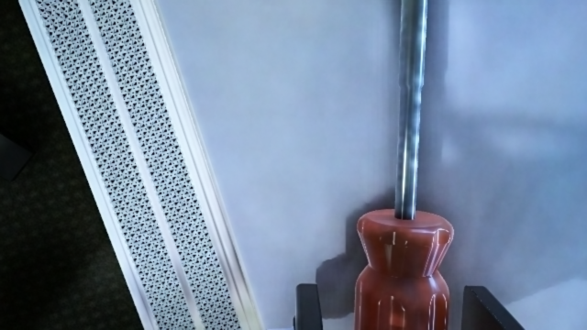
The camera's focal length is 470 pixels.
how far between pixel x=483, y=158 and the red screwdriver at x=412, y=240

0.049 m

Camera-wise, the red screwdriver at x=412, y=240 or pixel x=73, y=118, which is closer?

the red screwdriver at x=412, y=240

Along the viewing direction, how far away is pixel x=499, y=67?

0.159 m

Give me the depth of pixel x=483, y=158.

0.164 m

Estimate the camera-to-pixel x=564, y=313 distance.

0.177 m

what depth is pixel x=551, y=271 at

0.174 m

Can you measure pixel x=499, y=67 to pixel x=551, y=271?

0.078 m

